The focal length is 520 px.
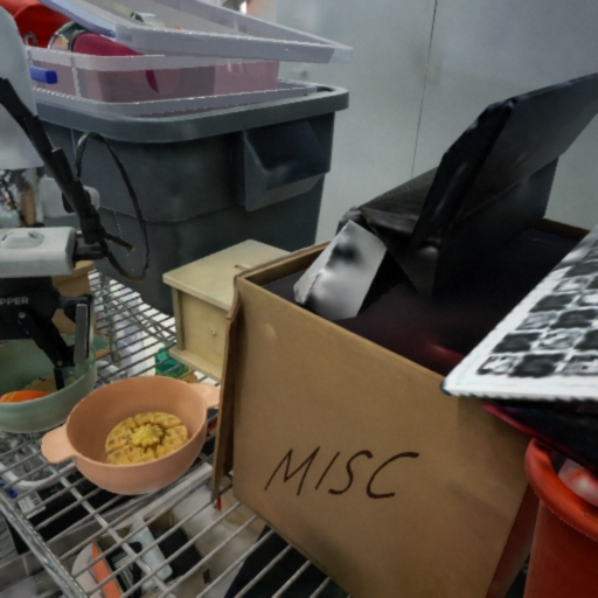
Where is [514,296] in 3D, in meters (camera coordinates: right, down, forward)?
(0.158, -0.002, 0.385)

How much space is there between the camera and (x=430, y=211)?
1.029 feet

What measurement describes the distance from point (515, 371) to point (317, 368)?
13.3 centimetres

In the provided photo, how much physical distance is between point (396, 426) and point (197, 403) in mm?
248

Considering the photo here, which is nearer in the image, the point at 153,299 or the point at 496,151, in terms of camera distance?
the point at 496,151

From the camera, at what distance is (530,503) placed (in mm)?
286

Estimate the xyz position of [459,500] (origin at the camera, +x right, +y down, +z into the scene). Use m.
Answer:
(0.086, 0.108, 0.281)

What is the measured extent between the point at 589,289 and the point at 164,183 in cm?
46.7

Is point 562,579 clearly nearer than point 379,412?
Yes

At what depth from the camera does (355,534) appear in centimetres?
35.1

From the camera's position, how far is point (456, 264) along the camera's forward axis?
1.258 ft

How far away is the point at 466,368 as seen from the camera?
0.808 ft

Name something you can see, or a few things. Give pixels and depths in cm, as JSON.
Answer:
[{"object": "peach bowl", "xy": [90, 435], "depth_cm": 48.1}]

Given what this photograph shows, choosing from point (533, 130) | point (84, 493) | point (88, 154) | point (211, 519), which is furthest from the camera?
point (84, 493)

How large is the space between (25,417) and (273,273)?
0.279 meters

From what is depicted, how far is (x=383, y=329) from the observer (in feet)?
1.071

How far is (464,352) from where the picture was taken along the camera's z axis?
0.310 m

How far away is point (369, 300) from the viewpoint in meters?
0.361
